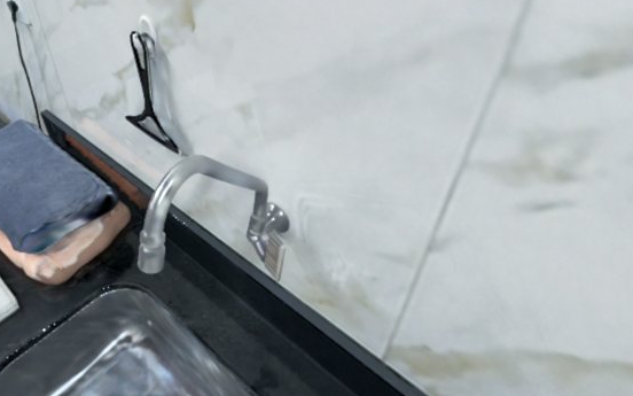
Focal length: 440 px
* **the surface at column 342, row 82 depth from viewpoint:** 43.4 cm
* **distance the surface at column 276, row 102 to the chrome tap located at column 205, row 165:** 15.1 cm
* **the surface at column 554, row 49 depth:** 32.7 cm
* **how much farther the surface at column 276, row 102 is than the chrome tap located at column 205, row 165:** 11.8 cm
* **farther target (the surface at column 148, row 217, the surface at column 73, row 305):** The surface at column 73, row 305
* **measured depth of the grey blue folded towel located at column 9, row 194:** 72.7 cm
